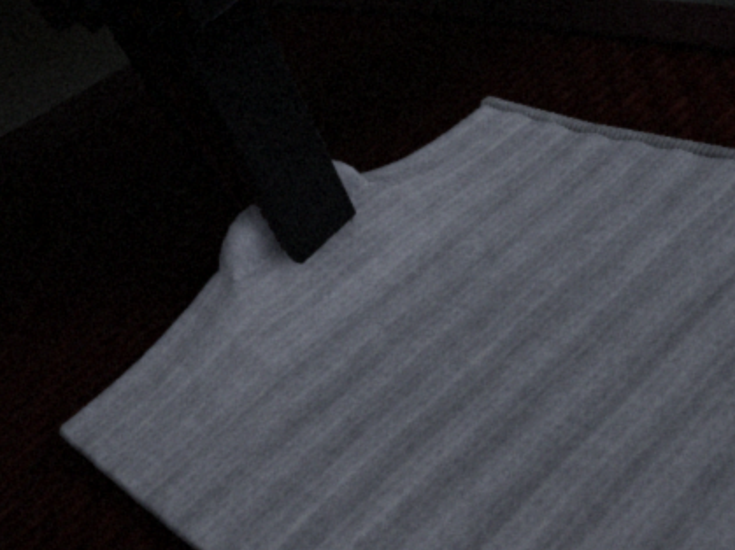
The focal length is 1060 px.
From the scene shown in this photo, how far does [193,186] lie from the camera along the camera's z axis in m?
0.38

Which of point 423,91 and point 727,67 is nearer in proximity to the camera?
point 727,67

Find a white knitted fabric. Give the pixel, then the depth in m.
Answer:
(662, 347), 0.232 m

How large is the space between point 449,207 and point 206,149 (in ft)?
0.23

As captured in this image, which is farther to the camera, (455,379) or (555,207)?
(555,207)

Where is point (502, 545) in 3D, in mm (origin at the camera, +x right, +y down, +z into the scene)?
(26, 52, 202)

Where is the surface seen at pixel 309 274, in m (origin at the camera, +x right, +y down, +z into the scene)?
(-0.016, 0.000, 0.287)

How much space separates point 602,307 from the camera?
0.25 m

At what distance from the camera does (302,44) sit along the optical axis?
45.8cm

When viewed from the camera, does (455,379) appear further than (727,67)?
No

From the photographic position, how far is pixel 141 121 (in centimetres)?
44.5

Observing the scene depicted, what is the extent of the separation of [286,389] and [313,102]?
176 mm

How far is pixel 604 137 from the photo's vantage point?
310mm

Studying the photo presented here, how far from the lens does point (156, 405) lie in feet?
0.88

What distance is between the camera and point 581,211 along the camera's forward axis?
0.28 meters

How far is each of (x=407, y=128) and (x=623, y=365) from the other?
0.16m

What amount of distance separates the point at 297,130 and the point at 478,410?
3.54 inches

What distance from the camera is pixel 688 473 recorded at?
0.20 metres
